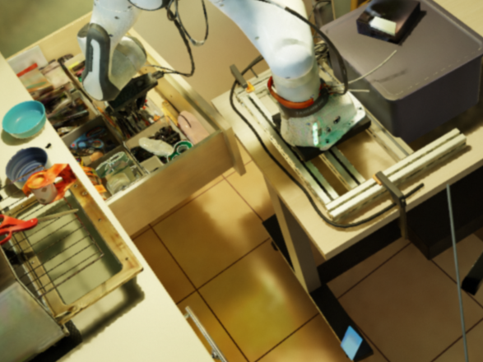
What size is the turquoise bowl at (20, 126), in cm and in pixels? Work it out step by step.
Physical span ≈ 11.7 cm
Edges: (10, 134), (41, 103)
Span in pixels = sqrt((41 - 10)^2 + (134 - 103)^2) = 44 px
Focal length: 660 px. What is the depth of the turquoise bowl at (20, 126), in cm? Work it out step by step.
Distance from the camera = focal length * physical span / span in pixels = 660 * 11.7 / 44 = 175.5 cm
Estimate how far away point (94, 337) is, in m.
1.34
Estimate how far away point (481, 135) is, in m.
1.67
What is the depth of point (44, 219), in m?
1.38
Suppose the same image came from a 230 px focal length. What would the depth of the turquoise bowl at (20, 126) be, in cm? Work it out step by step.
Distance from the camera = focal length * physical span / span in pixels = 230 * 11.7 / 44 = 61.2 cm
